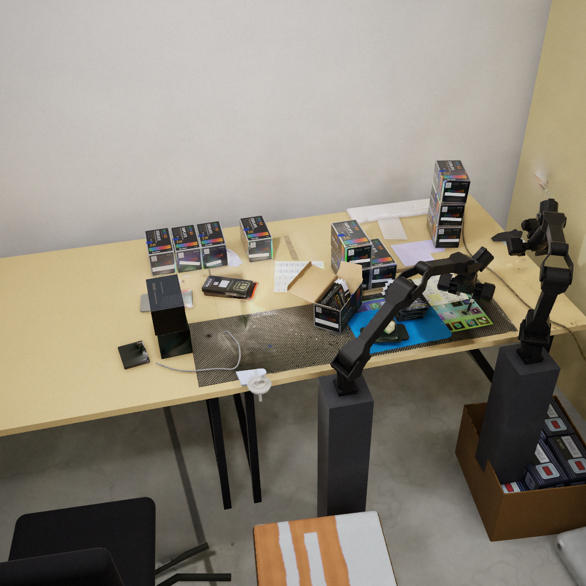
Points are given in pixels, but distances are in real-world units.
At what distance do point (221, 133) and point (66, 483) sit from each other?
1.567m

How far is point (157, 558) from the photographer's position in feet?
7.909

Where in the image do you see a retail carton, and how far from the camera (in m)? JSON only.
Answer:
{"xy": [456, 212], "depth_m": 2.562}

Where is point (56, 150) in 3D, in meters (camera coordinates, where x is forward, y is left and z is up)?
(2.571, 0.925, 0.557)

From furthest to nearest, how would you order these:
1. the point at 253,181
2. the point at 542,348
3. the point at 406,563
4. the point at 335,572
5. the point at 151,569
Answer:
the point at 253,181
the point at 406,563
the point at 542,348
the point at 335,572
the point at 151,569

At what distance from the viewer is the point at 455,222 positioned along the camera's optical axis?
2.589 meters

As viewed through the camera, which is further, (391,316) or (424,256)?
(424,256)

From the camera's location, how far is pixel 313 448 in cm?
280.9

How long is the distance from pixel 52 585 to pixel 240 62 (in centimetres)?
192.7

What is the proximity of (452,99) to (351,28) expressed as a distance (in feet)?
1.872

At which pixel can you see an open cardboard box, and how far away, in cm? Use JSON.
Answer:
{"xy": [311, 276], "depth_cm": 232.5}

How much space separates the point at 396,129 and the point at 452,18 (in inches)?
19.27

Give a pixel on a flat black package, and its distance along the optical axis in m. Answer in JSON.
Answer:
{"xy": [246, 285], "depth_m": 2.440}

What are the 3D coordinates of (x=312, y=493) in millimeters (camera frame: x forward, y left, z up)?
(2629, -77, -801)

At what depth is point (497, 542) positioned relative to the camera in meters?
2.439

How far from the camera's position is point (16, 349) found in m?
2.211

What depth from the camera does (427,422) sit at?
114.81 inches

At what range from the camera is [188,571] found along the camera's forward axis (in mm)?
2367

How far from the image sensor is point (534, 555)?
2394mm

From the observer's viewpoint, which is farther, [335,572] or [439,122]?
[439,122]
